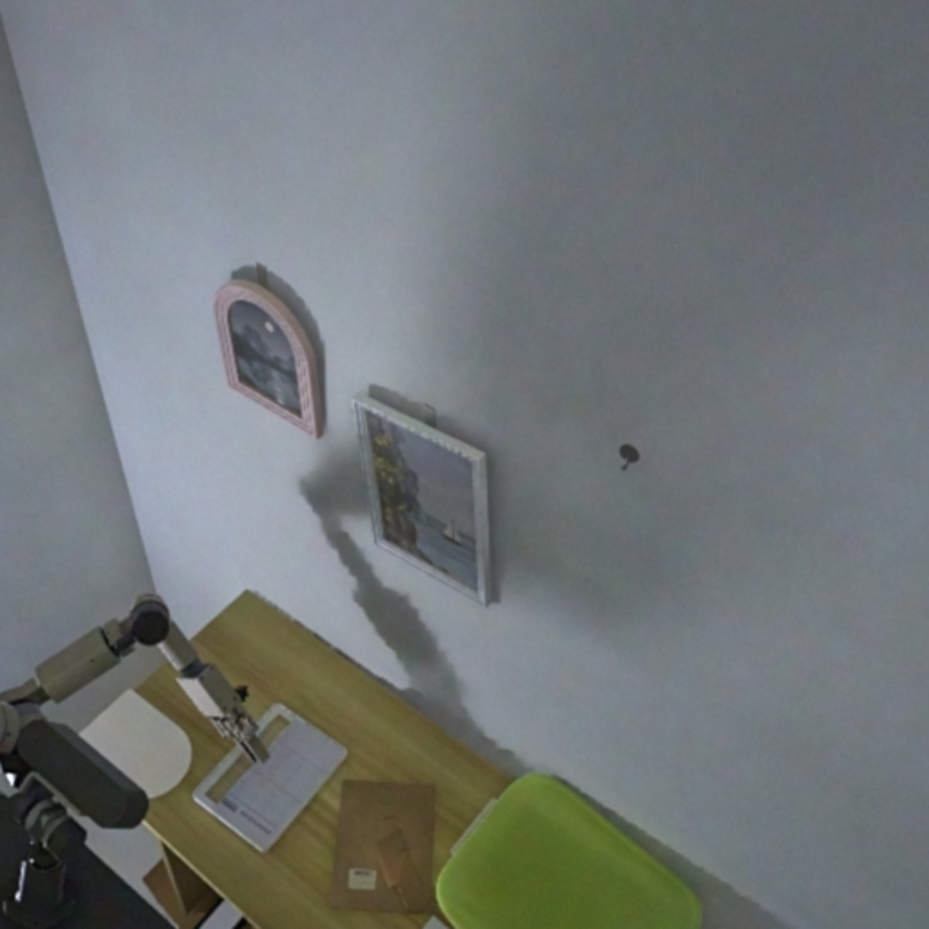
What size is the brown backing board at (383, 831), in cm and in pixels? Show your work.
Physical size ≈ 20.8 cm
Endpoints: (379, 910), (387, 782)
Size in pixels = √((387 - 379)² + (910 - 782)²) = 128 px
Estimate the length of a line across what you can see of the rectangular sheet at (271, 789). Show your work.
Physical size ≈ 20.7 cm
Endpoints: (241, 826), (319, 732)
Size in pixels = √((319 - 241)² + (826 - 732)²) = 122 px
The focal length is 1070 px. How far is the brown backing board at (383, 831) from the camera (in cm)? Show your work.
Distance = focal length · physical size / size in pixels = 1070 · 20.8 / 128 = 173.9 cm
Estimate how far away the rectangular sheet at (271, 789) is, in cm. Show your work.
Distance = focal length · physical size / size in pixels = 1070 · 20.7 / 122 = 181.5 cm
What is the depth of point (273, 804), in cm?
177.9
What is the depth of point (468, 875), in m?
1.621
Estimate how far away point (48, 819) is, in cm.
108.0
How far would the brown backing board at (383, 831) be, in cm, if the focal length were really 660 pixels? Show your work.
Distance = focal length · physical size / size in pixels = 660 · 20.8 / 128 = 107.2 cm
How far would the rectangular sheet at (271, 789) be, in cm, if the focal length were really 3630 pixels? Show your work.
Distance = focal length · physical size / size in pixels = 3630 · 20.7 / 122 = 615.9 cm
